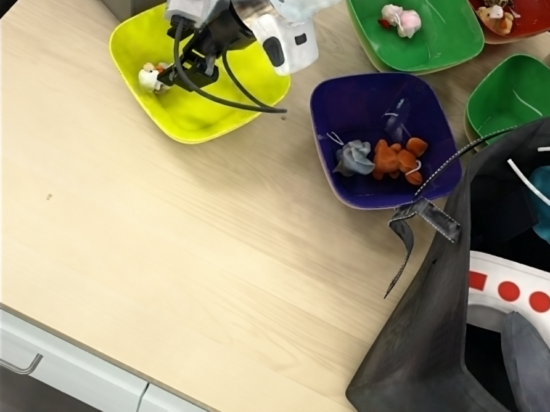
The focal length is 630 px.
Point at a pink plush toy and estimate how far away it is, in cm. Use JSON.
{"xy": [399, 17], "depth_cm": 99.4}
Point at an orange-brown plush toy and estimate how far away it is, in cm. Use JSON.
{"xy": [396, 155], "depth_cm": 87.8}
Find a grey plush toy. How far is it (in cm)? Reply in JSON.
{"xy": [352, 153], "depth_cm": 85.0}
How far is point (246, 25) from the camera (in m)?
0.683
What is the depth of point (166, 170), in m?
0.825
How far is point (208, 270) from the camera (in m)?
0.787
